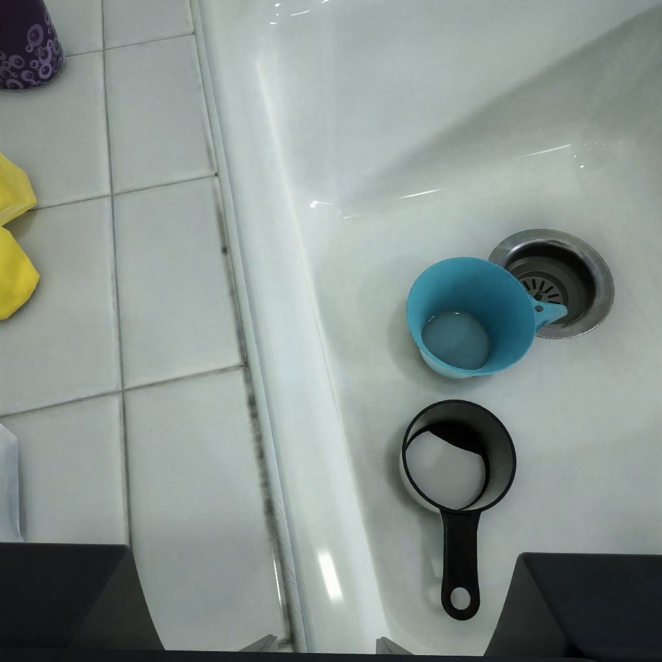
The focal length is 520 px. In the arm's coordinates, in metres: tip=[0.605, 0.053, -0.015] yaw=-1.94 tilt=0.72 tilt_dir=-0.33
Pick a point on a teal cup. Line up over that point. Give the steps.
Teal cup: at (485, 320)
Where the gripper would land: (333, 623)
Error right in the image ≈ 0.122 m
Error up in the image ≈ 0.207 m
Image right, in the arm's axes = (cos(yaw), sin(yaw)) = (cos(-1.94), sin(-1.94)) = (-0.361, -0.933)
Image up, in the arm's axes = (-sin(yaw), cos(yaw)) = (0.933, -0.361)
Move = error right × image right + error up × image up = 0.122 × (-0.361, -0.933) + 0.207 × (0.933, -0.361) = (0.149, -0.189) m
Target = tip + move = (0.605, 0.053) + (0.149, -0.189) = (0.754, -0.136) m
Distance to move = √(0.149² + (-0.189)²) = 0.241 m
Lined up before the move (within 0.02 m)? 0.241 ≥ 0.02, so no
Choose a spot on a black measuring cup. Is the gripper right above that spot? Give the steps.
Black measuring cup: at (471, 432)
Where the gripper would land: (333, 623)
Error right in the image ≈ 0.102 m
Error up in the image ≈ 0.112 m
Image right, in the arm's axes = (cos(yaw), sin(yaw)) = (cos(-1.94), sin(-1.94)) = (-0.361, -0.933)
Image up, in the arm's axes = (-sin(yaw), cos(yaw)) = (0.933, -0.361)
Move = error right × image right + error up × image up = 0.102 × (-0.361, -0.933) + 0.112 × (0.933, -0.361) = (0.068, -0.136) m
Target = tip + move = (0.605, 0.053) + (0.068, -0.136) = (0.673, -0.083) m
Distance to move = √(0.068² + (-0.136)²) = 0.152 m
Lined up (within 0.02 m)? 0.152 ≥ 0.02, so no
